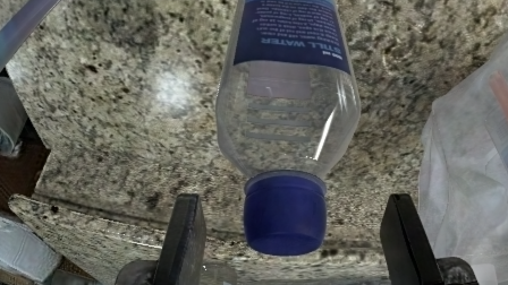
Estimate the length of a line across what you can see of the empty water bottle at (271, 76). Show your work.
Actual span ≈ 5.5 cm
Endpoints: (221, 76), (354, 76)
Apparent span = 354 − 221 = 133 px
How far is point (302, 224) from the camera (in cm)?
10.2
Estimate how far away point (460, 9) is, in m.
0.23
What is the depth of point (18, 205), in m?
0.30
